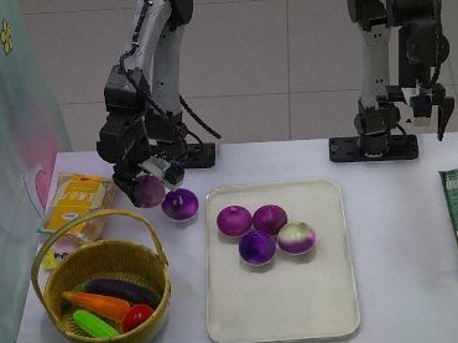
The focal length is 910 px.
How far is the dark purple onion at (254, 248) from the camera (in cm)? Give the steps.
Real size ~ 7.5 cm
Edge pixels: (239, 248), (276, 248)
Size in the image = 276 - 239 = 37 px
Depth = focal length * real size / size in the image = 910 * 7.5 / 37 = 184.5 cm
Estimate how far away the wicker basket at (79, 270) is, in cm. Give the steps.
Real size ~ 25.5 cm
Edge pixels: (47, 313), (165, 254)
Size in the image = sqrt((165 - 47)**2 + (313 - 254)**2) = 132 px
Depth = focal length * real size / size in the image = 910 * 25.5 / 132 = 175.8 cm
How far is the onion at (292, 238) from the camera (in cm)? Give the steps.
Real size ~ 8.0 cm
Edge pixels: (277, 238), (316, 238)
Size in the image = 316 - 277 = 39 px
Depth = focal length * real size / size in the image = 910 * 8.0 / 39 = 186.7 cm
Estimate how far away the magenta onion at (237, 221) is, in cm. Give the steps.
Real size ~ 7.4 cm
Edge pixels: (216, 221), (252, 221)
Size in the image = 252 - 216 = 36 px
Depth = focal length * real size / size in the image = 910 * 7.4 / 36 = 187.1 cm
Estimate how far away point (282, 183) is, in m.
2.02
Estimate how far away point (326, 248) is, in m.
1.90
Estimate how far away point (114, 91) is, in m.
1.77
